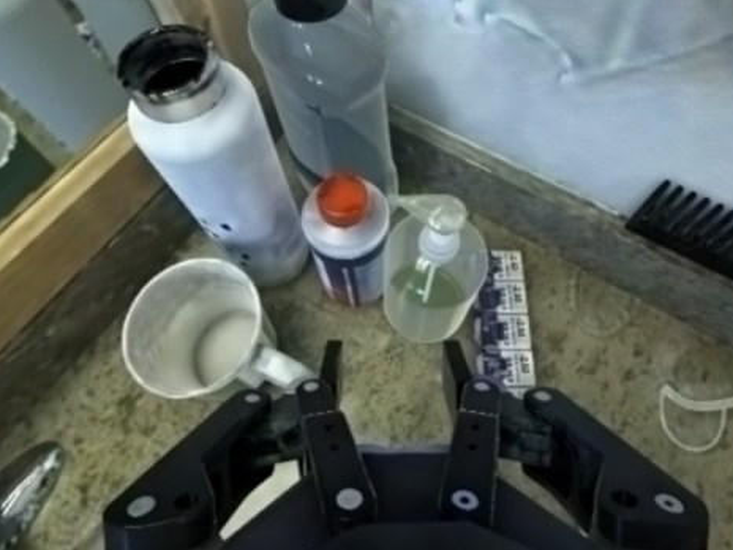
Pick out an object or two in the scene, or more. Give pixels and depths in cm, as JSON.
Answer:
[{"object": "mug", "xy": [206, 348], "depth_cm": 42.5}, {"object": "clear handwash bottle", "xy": [417, 307], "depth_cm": 32.6}, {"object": "black comb", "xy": [697, 252], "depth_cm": 34.6}, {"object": "white tall bottle", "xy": [226, 133], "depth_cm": 24.4}]

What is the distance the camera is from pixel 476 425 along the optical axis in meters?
0.140

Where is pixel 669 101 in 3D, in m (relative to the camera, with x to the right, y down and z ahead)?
(0.185, -0.110, 0.264)

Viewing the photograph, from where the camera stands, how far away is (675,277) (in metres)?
0.371

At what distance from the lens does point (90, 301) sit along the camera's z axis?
402mm

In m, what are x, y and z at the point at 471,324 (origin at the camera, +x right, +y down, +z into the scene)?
(0.097, 0.032, 0.429)

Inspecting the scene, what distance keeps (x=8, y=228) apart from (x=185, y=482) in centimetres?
28.2

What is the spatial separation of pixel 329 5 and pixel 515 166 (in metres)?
0.214

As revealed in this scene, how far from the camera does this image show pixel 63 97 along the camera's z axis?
29.3cm

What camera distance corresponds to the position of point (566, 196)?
1.243ft

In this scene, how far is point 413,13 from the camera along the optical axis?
0.315 m

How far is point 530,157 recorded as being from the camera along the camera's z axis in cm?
37.9

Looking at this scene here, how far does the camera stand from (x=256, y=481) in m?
0.164
